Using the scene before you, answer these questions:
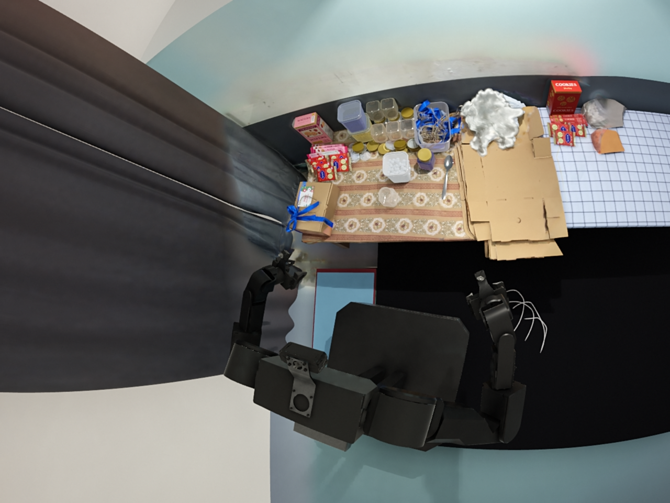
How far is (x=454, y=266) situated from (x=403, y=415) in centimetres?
105.9

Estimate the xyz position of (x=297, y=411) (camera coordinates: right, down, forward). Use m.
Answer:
(-0.080, 0.336, 0.570)

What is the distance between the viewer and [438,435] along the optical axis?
52.2 centimetres

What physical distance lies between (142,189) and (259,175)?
700 mm

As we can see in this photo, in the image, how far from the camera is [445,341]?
1.136 metres

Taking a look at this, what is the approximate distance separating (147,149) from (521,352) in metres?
1.803

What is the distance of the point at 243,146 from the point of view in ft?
4.542

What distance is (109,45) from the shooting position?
688mm

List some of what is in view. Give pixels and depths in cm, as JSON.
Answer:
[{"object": "red snack carton", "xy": [565, 97], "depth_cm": 81.9}, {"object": "white cotton stuffing", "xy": [495, 119], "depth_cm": 98.0}, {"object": "brown gift box", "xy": [311, 210], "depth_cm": 129.8}, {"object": "flattened cardboard", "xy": [498, 184], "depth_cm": 103.2}]

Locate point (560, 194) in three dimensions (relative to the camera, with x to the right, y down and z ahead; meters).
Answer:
(0.862, -0.219, 0.907)

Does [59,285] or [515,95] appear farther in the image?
[515,95]

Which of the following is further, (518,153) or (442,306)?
(442,306)

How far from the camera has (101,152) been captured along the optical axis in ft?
2.414

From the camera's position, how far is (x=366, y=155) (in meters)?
1.323

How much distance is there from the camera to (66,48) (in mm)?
548

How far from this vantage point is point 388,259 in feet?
5.151

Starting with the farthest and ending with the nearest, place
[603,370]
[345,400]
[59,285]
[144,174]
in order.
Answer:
[603,370] → [144,174] → [59,285] → [345,400]

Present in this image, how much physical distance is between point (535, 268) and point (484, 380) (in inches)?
23.41
